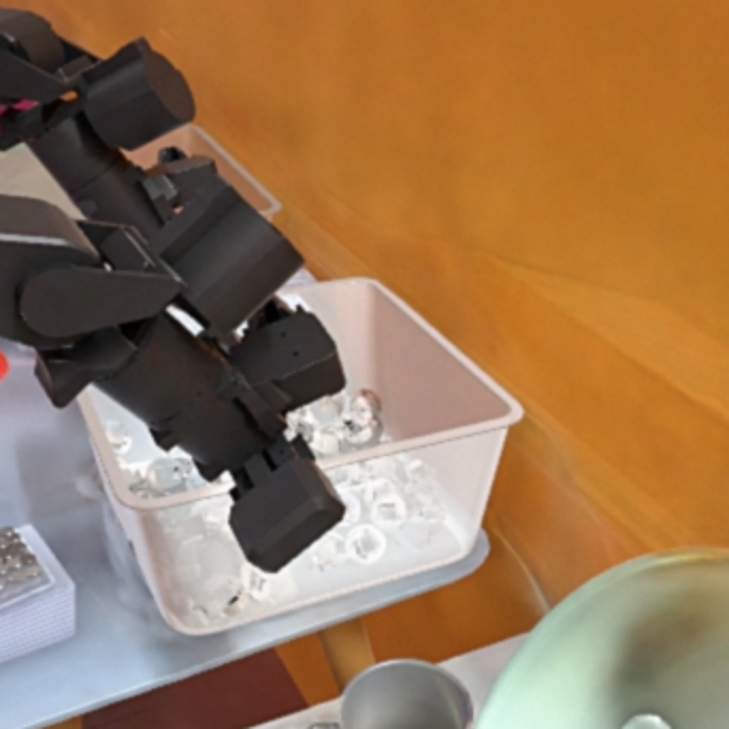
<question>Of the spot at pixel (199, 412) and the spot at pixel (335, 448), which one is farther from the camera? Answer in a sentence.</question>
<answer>Of the spot at pixel (335, 448) and the spot at pixel (199, 412), the one with the larger depth is the spot at pixel (335, 448).</answer>
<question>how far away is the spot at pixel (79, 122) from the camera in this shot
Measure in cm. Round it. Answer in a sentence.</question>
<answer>The range from the camera to the spot at pixel (79, 122) is 81cm.</answer>
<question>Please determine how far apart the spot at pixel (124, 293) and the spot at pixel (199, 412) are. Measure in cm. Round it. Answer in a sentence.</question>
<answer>The straight-line distance between the spot at pixel (124, 293) and the spot at pixel (199, 412) is 9cm.</answer>
